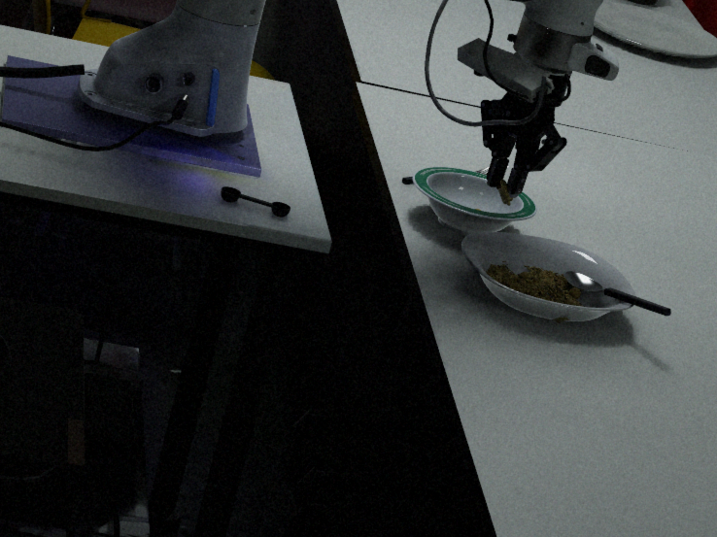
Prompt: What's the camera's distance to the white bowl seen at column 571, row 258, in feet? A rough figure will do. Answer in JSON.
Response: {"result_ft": 10}

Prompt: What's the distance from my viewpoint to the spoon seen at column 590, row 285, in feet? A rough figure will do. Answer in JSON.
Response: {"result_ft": 10}

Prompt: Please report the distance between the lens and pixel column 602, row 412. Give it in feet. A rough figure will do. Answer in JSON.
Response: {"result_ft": 9}

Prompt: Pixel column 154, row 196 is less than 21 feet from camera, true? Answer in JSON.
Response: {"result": true}

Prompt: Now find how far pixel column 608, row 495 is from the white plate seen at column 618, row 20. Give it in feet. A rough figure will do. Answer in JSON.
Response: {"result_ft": 6}

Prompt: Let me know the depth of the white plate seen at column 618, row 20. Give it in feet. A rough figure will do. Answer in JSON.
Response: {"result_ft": 14}

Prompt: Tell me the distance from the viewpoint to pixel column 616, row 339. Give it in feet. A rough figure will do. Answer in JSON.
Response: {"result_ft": 9}

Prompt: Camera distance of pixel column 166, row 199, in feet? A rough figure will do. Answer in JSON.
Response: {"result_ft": 9}

